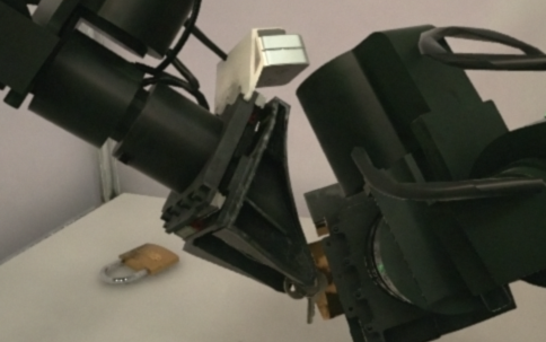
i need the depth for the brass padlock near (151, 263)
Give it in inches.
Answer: About 33.3 in
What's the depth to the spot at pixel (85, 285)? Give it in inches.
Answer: About 32.5 in
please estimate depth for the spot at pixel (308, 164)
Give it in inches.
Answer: About 40.7 in
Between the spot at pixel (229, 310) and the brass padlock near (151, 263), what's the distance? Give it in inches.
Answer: About 5.8 in
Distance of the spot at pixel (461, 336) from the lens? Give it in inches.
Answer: About 27.2 in
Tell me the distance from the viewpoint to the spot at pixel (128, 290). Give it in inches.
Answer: About 31.8 in
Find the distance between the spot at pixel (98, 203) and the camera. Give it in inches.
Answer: About 47.4 in
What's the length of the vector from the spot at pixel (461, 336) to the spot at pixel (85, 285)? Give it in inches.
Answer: About 18.8 in
